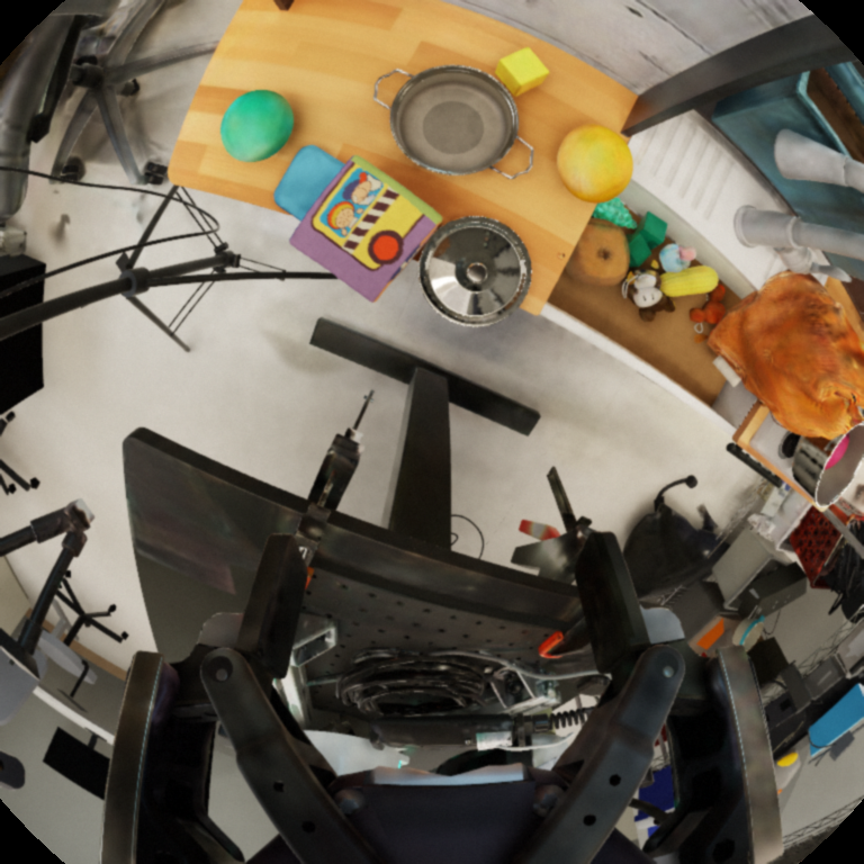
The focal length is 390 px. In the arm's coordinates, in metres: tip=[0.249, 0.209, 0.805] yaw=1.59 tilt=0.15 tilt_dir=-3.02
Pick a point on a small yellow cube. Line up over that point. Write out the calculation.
Small yellow cube: pixel (523, 69)
Spot straight below the gripper: (438, 273)
Error right in the image: about 0.065 m
Error up in the image: about 0.235 m
Image right, in the arm's axes = (cos(yaw), sin(yaw)) = (cos(1.59), sin(1.59)) = (-0.019, 1.000)
Image up, in the arm's axes = (-sin(yaw), cos(yaw)) = (-1.000, -0.019)
Move = error right * image right + error up * image up = 0.065 * (-0.019, 1.000) + 0.235 * (-1.000, -0.019) = (-0.236, 0.061) m
Goal = tip + move = (0.249, 0.209) + (-0.236, 0.061) = (0.013, 0.270) m
Distance to move = sqrt((-0.236)^2 + 0.061^2) = 0.244 m
Lined up to begin with (within 0.02 m)? 0.244 >= 0.02, so no
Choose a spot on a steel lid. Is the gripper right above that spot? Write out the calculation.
Steel lid: pixel (470, 290)
Spot straight below the gripper: (438, 273)
Error right in the image: about 0.027 m
Error up in the image: about 0.036 m (as if seen from straight overhead; perspective puts the point's pixel below the landing spot)
Image right, in the arm's axes = (cos(yaw), sin(yaw)) = (cos(1.59), sin(1.59)) = (-0.019, 1.000)
Image up, in the arm's axes = (-sin(yaw), cos(yaw)) = (-1.000, -0.019)
Move = error right * image right + error up * image up = 0.027 * (-0.019, 1.000) + 0.036 * (-1.000, -0.019) = (-0.037, 0.026) m
Goal = tip + move = (0.249, 0.209) + (-0.037, 0.026) = (0.212, 0.235) m
Distance to move = sqrt((-0.037)^2 + 0.026^2) = 0.045 m
Lined up (within 0.02 m)? 0.045 >= 0.02, so no
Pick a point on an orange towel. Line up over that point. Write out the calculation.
Orange towel: pixel (788, 370)
Spot straight below the gripper: (438, 273)
Error right in the image: about 0.343 m
Error up in the image: about 0.009 m (as if seen from straight overhead; perspective puts the point's pixel below the landing spot)
Image right, in the arm's axes = (cos(yaw), sin(yaw)) = (cos(1.59), sin(1.59)) = (-0.019, 1.000)
Image up, in the arm's axes = (-sin(yaw), cos(yaw)) = (-1.000, -0.019)
Move = error right * image right + error up * image up = 0.343 * (-0.019, 1.000) + 0.009 * (-1.000, -0.019) = (-0.016, 0.343) m
Goal = tip + move = (0.249, 0.209) + (-0.016, 0.343) = (0.233, 0.552) m
Distance to move = sqrt((-0.016)^2 + 0.343^2) = 0.343 m
Lined up to begin with (within 0.02 m)? 0.343 >= 0.02, so no
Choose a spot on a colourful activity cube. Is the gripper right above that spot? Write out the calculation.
Colourful activity cube: pixel (371, 236)
Spot straight below the gripper: (438, 273)
Error right in the image: about -0.045 m
Error up in the image: about 0.084 m
Image right, in the arm's axes = (cos(yaw), sin(yaw)) = (cos(1.59), sin(1.59)) = (-0.019, 1.000)
Image up, in the arm's axes = (-sin(yaw), cos(yaw)) = (-1.000, -0.019)
Move = error right * image right + error up * image up = -0.045 * (-0.019, 1.000) + 0.084 * (-1.000, -0.019) = (-0.083, -0.047) m
Goal = tip + move = (0.249, 0.209) + (-0.083, -0.047) = (0.166, 0.162) m
Distance to move = sqrt((-0.083)^2 + (-0.047)^2) = 0.095 m
Lined up (within 0.02 m)? 0.095 >= 0.02, so no
